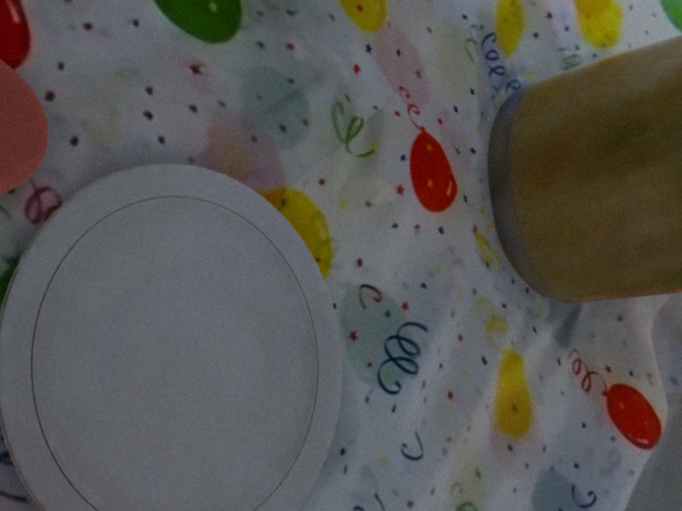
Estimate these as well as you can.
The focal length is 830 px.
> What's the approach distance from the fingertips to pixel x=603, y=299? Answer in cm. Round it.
around 30 cm
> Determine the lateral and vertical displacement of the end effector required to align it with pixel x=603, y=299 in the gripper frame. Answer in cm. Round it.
21 cm right and 3 cm up
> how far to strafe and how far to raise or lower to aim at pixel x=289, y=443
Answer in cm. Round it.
5 cm right and 4 cm down
